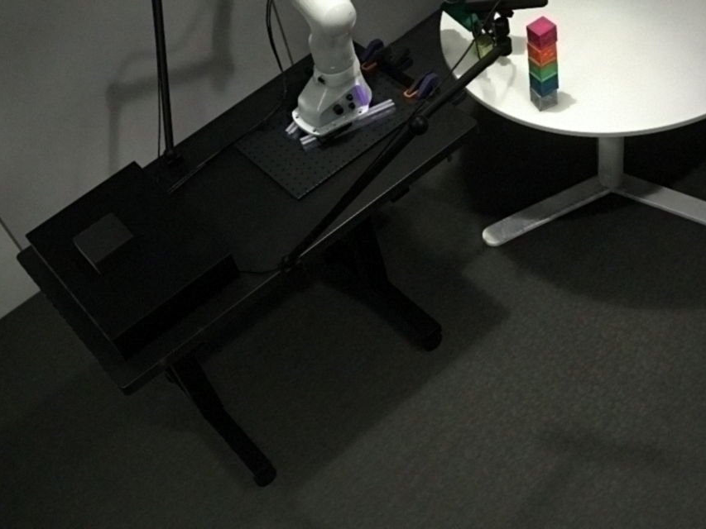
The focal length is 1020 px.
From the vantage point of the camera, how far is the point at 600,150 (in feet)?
11.114

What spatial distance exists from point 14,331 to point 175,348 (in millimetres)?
1432

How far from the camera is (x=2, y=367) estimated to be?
3526 millimetres

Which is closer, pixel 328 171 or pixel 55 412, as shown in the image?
pixel 328 171

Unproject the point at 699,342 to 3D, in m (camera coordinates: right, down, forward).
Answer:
(1.040, 0.235, 3.093)

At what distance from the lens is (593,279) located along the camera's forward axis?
3.304 metres

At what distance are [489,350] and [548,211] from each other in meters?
0.575

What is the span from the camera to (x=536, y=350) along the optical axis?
317.8cm

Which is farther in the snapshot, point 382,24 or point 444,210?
point 382,24

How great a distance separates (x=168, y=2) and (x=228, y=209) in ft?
3.509

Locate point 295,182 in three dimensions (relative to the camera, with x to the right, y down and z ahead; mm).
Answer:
(-149, -215, 2668)

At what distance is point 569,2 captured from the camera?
3.020 m

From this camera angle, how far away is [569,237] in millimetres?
3425

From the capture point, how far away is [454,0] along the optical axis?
2.689 metres

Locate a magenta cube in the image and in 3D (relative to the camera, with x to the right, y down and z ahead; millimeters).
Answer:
(541, 27), at (473, -595, 2576)

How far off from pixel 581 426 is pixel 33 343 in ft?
6.191

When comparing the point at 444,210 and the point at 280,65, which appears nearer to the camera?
the point at 280,65

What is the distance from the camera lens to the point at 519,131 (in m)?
3.768
